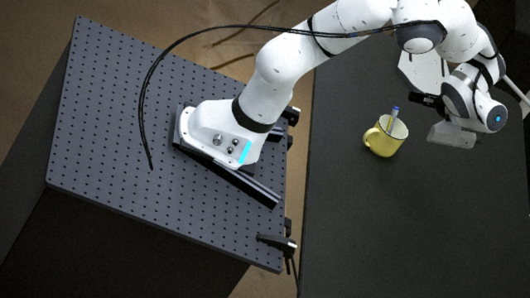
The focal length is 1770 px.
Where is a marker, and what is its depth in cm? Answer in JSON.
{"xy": [389, 131], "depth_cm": 483.1}
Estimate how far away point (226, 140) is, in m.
4.37
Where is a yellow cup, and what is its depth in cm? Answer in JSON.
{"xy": [376, 140], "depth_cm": 480.9}
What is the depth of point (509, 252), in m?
4.82
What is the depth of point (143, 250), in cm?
424.4
